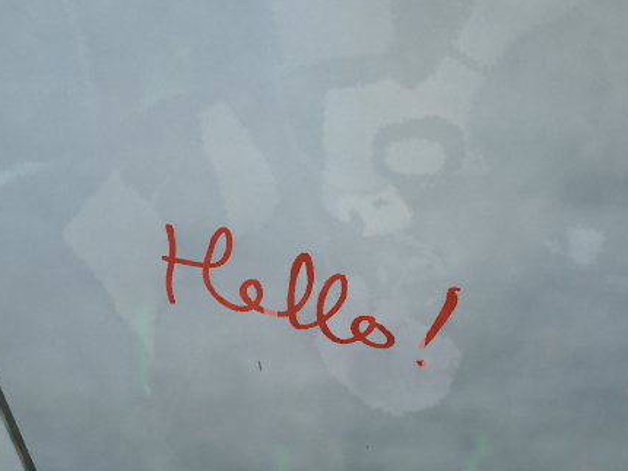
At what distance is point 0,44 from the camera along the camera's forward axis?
0.829ft

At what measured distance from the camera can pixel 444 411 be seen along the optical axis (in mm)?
368

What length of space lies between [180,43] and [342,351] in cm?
19.9

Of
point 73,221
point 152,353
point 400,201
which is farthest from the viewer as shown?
point 152,353

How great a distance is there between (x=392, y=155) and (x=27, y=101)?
17.5 centimetres

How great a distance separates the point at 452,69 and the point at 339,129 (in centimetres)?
5.7

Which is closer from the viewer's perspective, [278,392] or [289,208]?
[289,208]

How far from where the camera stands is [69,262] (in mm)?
321

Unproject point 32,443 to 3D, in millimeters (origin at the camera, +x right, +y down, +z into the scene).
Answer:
(-206, 152, 421)

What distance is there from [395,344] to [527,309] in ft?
0.260

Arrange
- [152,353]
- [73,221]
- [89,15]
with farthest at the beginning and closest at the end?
[152,353] > [73,221] > [89,15]

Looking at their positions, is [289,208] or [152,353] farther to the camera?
[152,353]

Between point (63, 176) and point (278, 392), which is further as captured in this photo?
point (278, 392)

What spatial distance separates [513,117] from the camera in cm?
25.2

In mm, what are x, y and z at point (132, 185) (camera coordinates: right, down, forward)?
(-93, -26, 289)

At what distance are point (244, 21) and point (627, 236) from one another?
0.216m

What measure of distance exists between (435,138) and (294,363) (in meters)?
0.171

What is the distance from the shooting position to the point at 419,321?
1.067 ft

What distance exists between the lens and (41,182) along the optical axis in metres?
0.292

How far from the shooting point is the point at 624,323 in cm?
31.5

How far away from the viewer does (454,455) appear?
1.287 ft

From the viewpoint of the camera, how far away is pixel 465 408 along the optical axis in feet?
1.196

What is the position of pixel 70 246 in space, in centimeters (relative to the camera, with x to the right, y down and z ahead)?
(-13.5, 0.6, 31.4)
